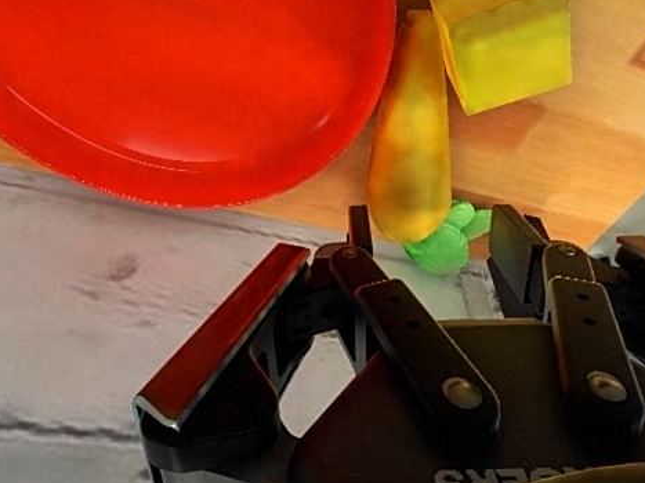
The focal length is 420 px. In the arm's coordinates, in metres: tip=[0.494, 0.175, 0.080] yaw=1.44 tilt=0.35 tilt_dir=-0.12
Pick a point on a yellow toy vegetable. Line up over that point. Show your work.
Yellow toy vegetable: pixel (426, 227)
Spot straight below the gripper: (419, 188)
Gap right in the image ≈ 0.005 m
Gap up in the image ≈ -0.023 m
Image right, in the arm's axes = (cos(yaw), sin(yaw)) = (cos(1.44), sin(1.44)) = (0.130, 0.991)
Image up, in the arm's axes = (-sin(yaw), cos(yaw)) = (-0.991, 0.130)
Move = gap right × image right + gap up × image up = 0.005 × (0.130, 0.991) + (-0.023) × (-0.991, 0.130) = (0.023, 0.002) m
Goal = tip + move = (0.494, 0.175) + (0.023, 0.002) = (0.517, 0.177) m
Length of the move = √(0.023² + 0.002²) = 0.023 m
Lined up to begin with (within 0.02 m)? 0.023 ≥ 0.02, so no
